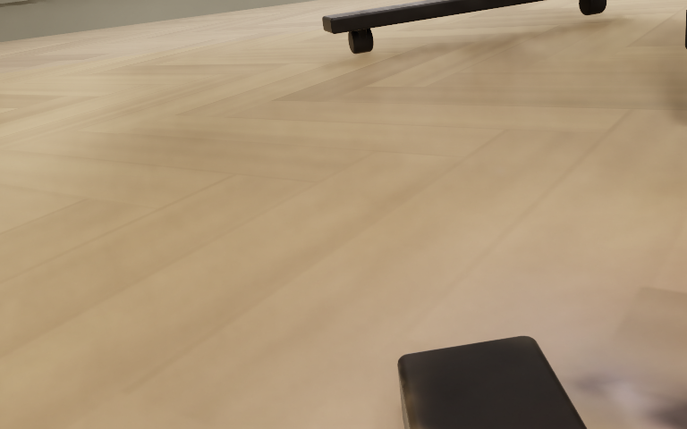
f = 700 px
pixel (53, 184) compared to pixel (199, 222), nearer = pixel (199, 222)
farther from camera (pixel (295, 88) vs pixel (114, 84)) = pixel (114, 84)
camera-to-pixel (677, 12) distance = 1.283 m
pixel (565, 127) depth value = 0.647 m
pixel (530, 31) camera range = 1.274 m
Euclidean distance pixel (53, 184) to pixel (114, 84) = 0.638 m
